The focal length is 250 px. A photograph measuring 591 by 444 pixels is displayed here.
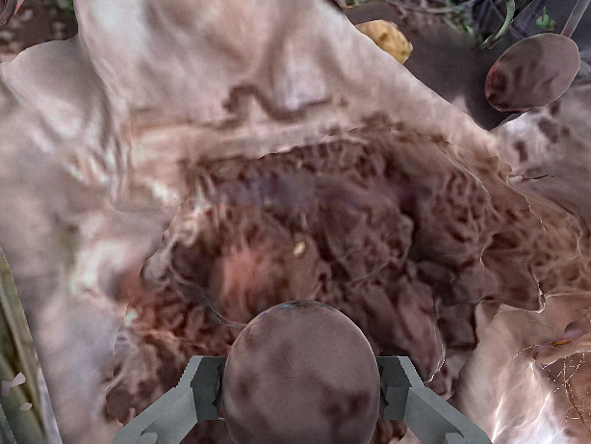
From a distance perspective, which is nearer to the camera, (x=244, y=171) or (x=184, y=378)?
(x=184, y=378)

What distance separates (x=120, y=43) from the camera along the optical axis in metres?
0.15

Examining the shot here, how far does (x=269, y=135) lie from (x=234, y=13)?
3.33 inches

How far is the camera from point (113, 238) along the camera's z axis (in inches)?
8.18

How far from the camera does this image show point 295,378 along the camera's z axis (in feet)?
0.28

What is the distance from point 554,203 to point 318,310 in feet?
0.72

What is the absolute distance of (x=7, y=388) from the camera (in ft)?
0.51

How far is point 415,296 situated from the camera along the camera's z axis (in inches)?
7.63

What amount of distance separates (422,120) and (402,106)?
23mm

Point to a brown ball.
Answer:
(330, 403)

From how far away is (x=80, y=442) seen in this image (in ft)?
0.55

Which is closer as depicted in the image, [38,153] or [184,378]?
[184,378]

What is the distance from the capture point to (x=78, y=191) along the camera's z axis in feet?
0.67

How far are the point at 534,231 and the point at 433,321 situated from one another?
0.09 metres

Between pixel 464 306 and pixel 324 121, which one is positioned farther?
pixel 324 121

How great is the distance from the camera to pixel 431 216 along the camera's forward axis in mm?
186

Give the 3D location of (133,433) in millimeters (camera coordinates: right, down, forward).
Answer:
(-52, 68, 80)

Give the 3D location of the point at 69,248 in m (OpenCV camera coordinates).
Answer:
(-0.177, 0.020, 0.199)
